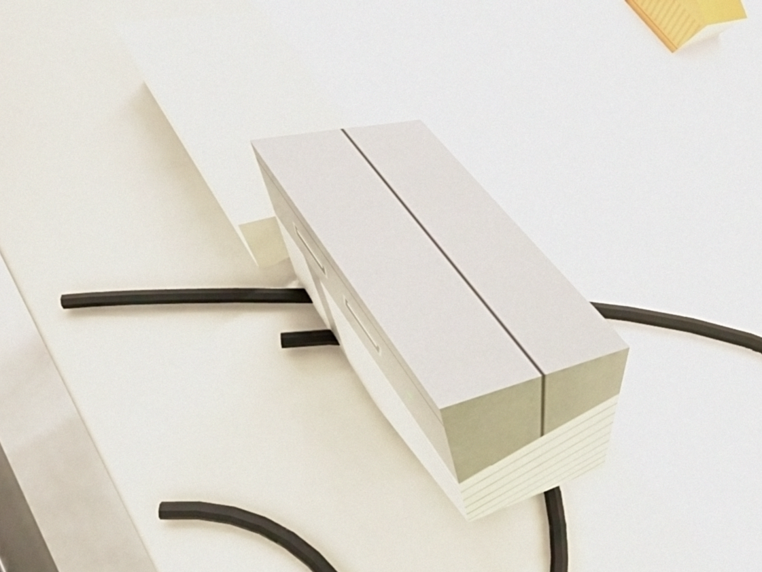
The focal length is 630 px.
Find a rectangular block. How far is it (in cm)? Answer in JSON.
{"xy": [540, 370], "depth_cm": 10.5}
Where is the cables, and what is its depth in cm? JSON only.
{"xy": [83, 297], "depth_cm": 19.4}
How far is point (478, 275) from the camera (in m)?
0.12
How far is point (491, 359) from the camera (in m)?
0.10
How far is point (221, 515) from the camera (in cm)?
17.5
